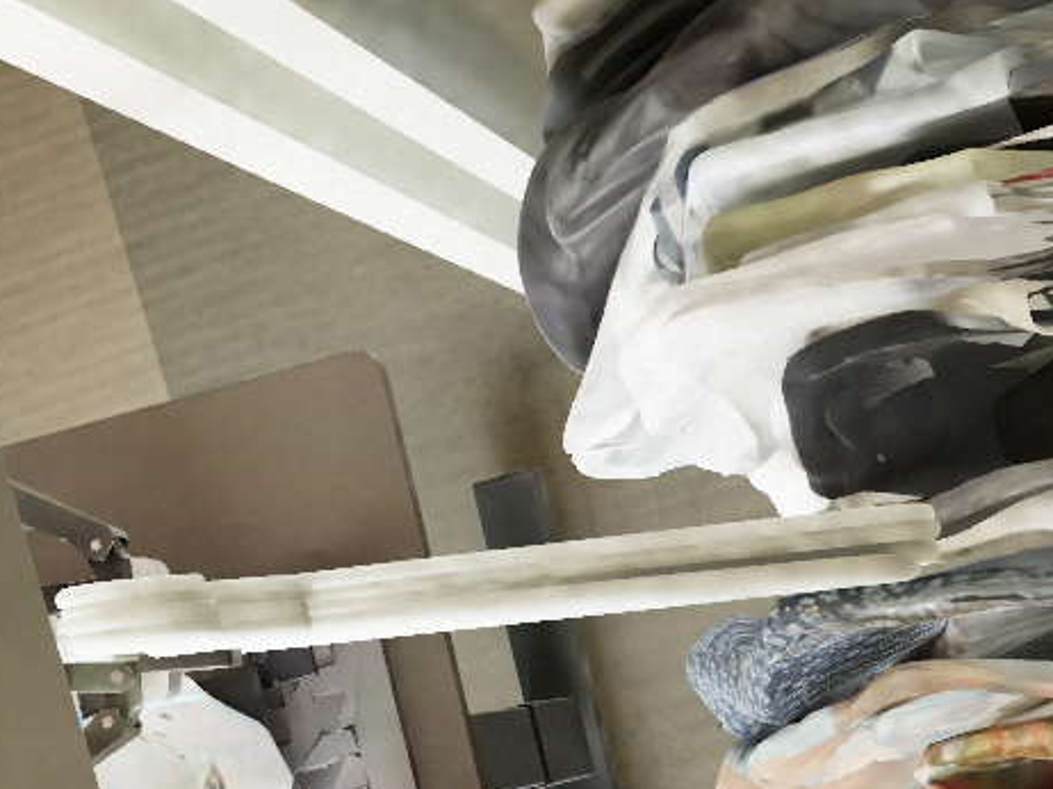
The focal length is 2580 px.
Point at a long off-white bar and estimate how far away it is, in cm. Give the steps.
Position in the image: (131, 614)
Opposite edges: (64, 623), (941, 550)
Size in the image = sqrt((941 - 64)^2 + (623 - 550)^2) = 880 px
Physical size: about 30.7 cm
Depth = focal length * physical size / size in the image = 2580 * 30.7 / 880 = 90.0 cm
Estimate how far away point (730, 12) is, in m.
1.091
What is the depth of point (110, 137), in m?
2.811
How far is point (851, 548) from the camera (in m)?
0.935
